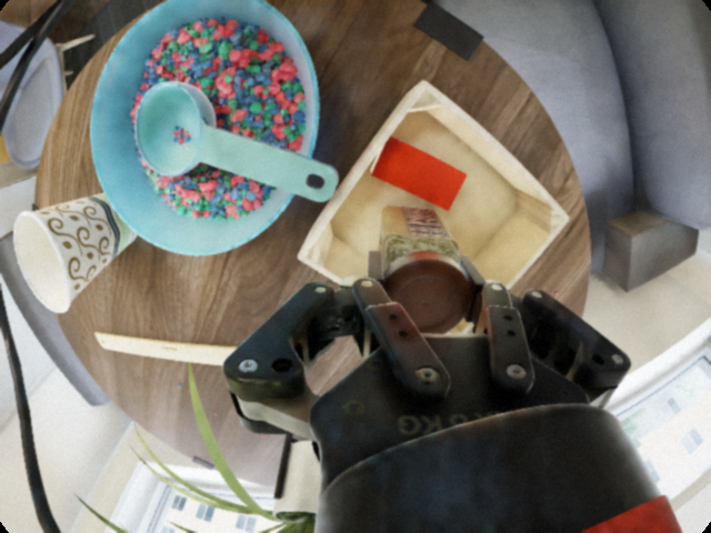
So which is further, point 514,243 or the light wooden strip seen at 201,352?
The light wooden strip seen at 201,352.
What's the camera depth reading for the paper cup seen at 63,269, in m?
Approximately 0.141 m.
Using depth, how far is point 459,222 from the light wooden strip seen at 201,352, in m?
Approximately 0.304 m.
